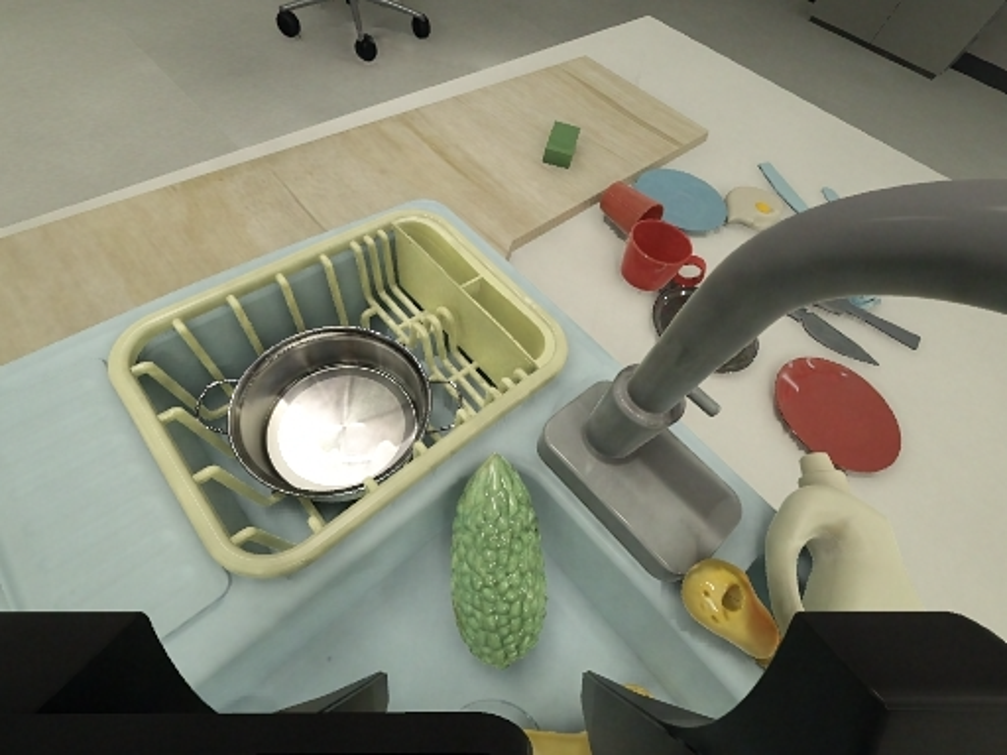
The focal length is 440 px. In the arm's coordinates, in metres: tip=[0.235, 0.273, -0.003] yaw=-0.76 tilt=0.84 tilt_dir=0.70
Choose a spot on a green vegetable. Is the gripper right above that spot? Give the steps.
Green vegetable: at (498, 624)
Spot straight below the gripper: (465, 673)
Gap right in the image ≈ 0.010 m
Gap up in the image ≈ 0.019 m
Image right, in the arm's axes = (cos(yaw), sin(yaw)) = (cos(-0.76), sin(-0.76)) = (0.725, -0.689)
Image up, in the arm's axes = (-sin(yaw), cos(yaw)) = (0.689, 0.725)
Move = gap right × image right + gap up × image up = 0.010 × (0.725, -0.689) + 0.019 × (0.689, 0.725) = (0.020, 0.007) m
Goal = tip + move = (0.235, 0.273) + (0.020, 0.007) = (0.255, 0.280) m
Length of the move = √(0.020² + 0.007²) = 0.021 m
Lined up (within 0.02 m)? 0.021 ≥ 0.02, so no
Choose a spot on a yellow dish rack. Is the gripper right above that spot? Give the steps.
Yellow dish rack: at (532, 343)
Spot straight below the gripper: (465, 673)
Gap right in the image ≈ 0.027 m
Gap up in the image ≈ 0.156 m
Image right, in the arm's axes = (cos(yaw), sin(yaw)) = (cos(-0.76), sin(-0.76)) = (0.725, -0.689)
Image up, in the arm's axes = (-sin(yaw), cos(yaw)) = (0.689, 0.725)
Move = gap right × image right + gap up × image up = 0.027 × (0.725, -0.689) + 0.156 × (0.689, 0.725) = (0.127, 0.094) m
Goal = tip + move = (0.235, 0.273) + (0.127, 0.094) = (0.362, 0.367) m
Length of the move = √(0.127² + 0.094²) = 0.158 m
Lined up (within 0.02 m)? 0.158 ≥ 0.02, so no
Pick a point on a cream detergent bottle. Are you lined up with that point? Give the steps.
Cream detergent bottle: at (840, 531)
Spot straight below the gripper: (465, 673)
Gap right in the image ≈ 0.144 m
Gap up in the image ≈ 0.050 m
Image right, in the arm's axes = (cos(yaw), sin(yaw)) = (cos(-0.76), sin(-0.76)) = (0.725, -0.689)
Image up, in the arm's axes = (-sin(yaw), cos(yaw)) = (0.689, 0.725)
Move = gap right × image right + gap up × image up = 0.144 × (0.725, -0.689) + 0.050 × (0.689, 0.725) = (0.139, -0.063) m
Goal = tip + move = (0.235, 0.273) + (0.139, -0.063) = (0.374, 0.210) m
Length of the move = √(0.139² + (-0.063)²) = 0.153 m
Lined up (within 0.02 m)? 0.153 ≥ 0.02, so no
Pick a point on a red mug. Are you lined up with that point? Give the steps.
Red mug: at (659, 238)
Spot straight below the gripper: (465, 673)
Gap right in the image ≈ 0.170 m
Gap up in the image ≈ 0.339 m
Image right, in the arm's axes = (cos(yaw), sin(yaw)) = (cos(-0.76), sin(-0.76)) = (0.725, -0.689)
Image up, in the arm's axes = (-sin(yaw), cos(yaw)) = (0.689, 0.725)
Move = gap right × image right + gap up × image up = 0.170 × (0.725, -0.689) + 0.339 × (0.689, 0.725) = (0.357, 0.129) m
Goal = tip + move = (0.235, 0.273) + (0.357, 0.129) = (0.592, 0.402) m
Length of the move = √(0.357² + 0.129²) = 0.380 m
Lined up (within 0.02 m)? 0.380 ≥ 0.02, so no
